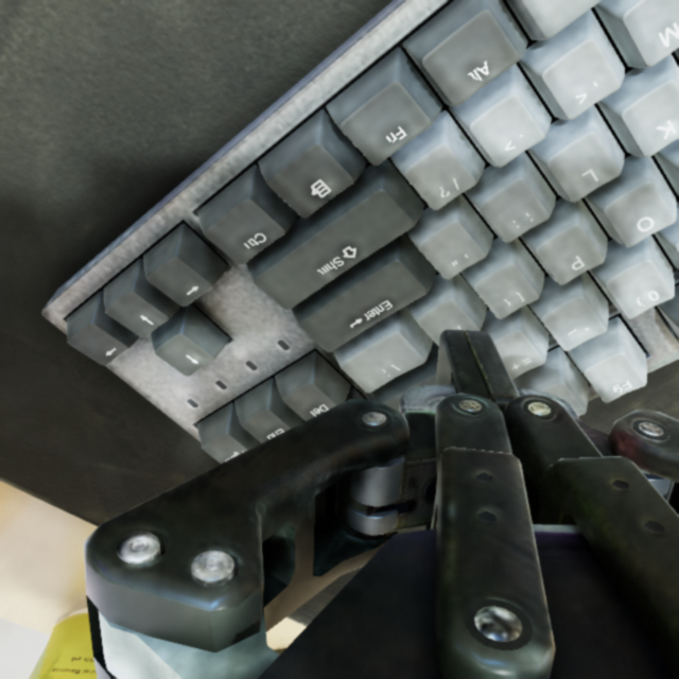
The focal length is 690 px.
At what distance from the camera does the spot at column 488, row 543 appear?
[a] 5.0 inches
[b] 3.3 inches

[b]

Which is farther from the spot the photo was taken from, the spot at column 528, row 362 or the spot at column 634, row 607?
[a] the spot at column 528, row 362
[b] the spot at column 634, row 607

[a]

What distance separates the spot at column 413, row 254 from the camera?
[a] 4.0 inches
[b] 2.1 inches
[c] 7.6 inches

[c]

